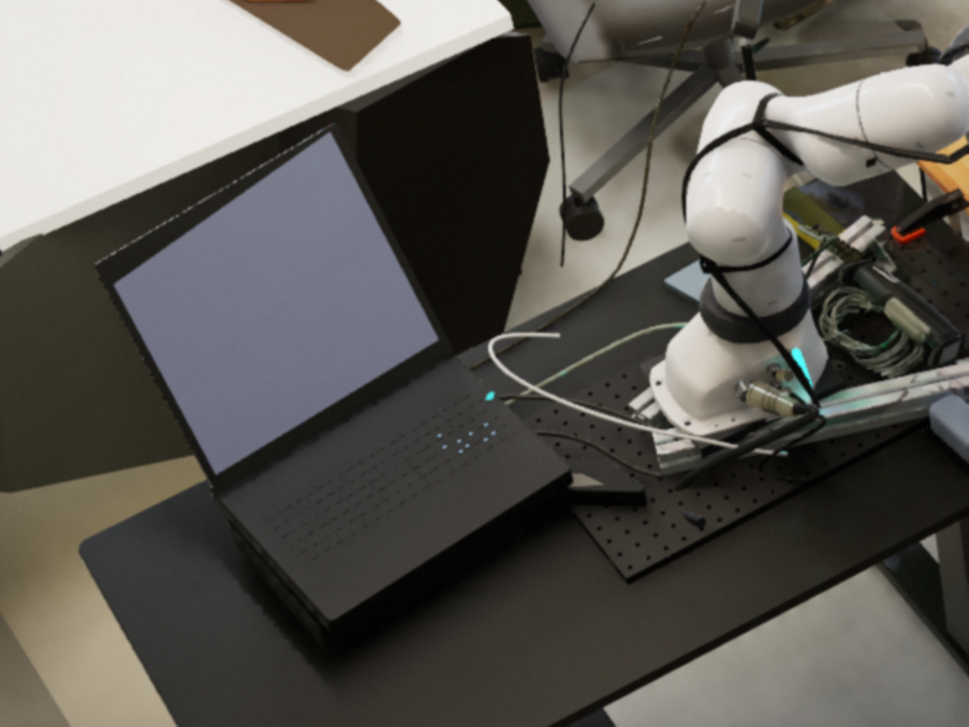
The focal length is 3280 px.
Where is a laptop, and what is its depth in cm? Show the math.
Location: (392, 466)
Endpoints: (208, 196), (444, 565)
Span in the image = √((444 - 208)² + (565 - 196)²) = 438 px
Real span ≈ 54.3 cm
Depth = focal length × real span / span in the image = 3280 × 54.3 / 438 = 406.6 cm
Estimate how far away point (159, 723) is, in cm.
489.2
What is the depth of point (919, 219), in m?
4.28
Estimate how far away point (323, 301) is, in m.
4.12
